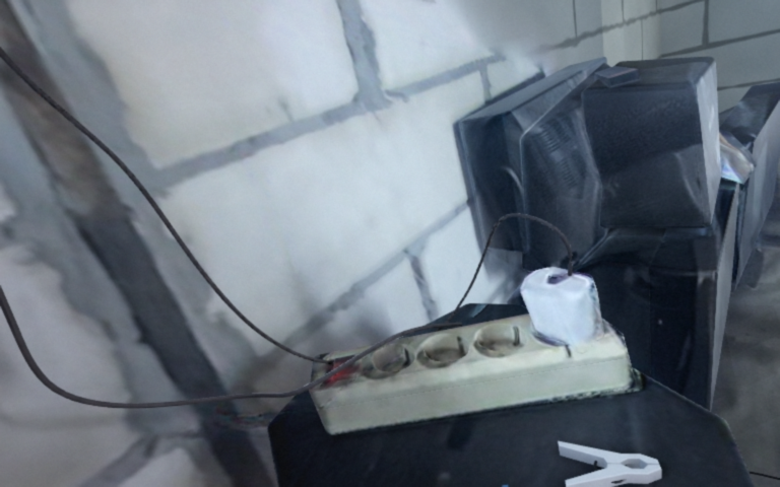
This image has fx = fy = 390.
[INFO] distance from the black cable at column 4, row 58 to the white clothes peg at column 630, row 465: 39.6 centimeters
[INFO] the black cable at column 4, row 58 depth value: 18.5 centimeters
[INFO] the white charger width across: 4.7 centimeters
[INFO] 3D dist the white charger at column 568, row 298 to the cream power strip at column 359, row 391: 16.6 centimeters
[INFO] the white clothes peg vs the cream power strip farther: the cream power strip
